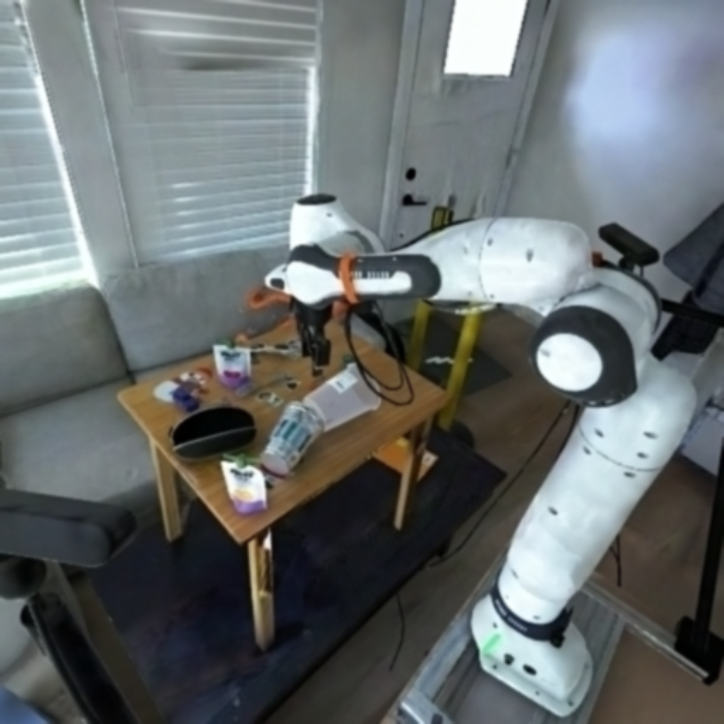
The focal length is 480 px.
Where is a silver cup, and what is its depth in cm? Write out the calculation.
Pixel: (289, 447)
Edge pixels: (264, 466), (312, 408)
Apparent size = √((312 − 264)² + (466 − 408)²) = 75 px
Physical size ≈ 14.4 cm
Depth = focal length × physical size ÷ apparent size = 480 × 14.4 ÷ 75 = 92.2 cm
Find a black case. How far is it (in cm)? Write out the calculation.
Pixel: (201, 429)
Edge pixels: (172, 443), (254, 419)
Apparent size = √((254 − 172)² + (443 − 419)²) = 85 px
Physical size ≈ 16.5 cm
Depth = focal length × physical size ÷ apparent size = 480 × 16.5 ÷ 85 = 93.2 cm
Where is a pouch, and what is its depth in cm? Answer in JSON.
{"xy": [238, 471], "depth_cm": 80.5}
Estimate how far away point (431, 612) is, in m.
1.674
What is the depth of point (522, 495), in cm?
213.8
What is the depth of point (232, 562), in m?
1.338
